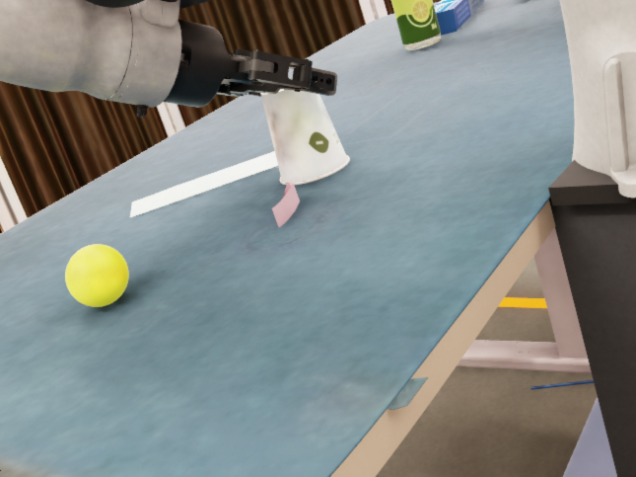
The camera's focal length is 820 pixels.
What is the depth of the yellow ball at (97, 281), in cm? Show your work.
True span ≈ 5.0 cm
Edge pixels: (97, 243), (97, 306)
Span in the image = 306 − 243 = 63 px
Distance from the camera = focal length × true span ÷ span in the image = 820 × 5.0 ÷ 63 = 65.1 cm
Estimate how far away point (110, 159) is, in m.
1.82
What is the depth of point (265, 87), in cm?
75.6
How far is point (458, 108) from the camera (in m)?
0.88
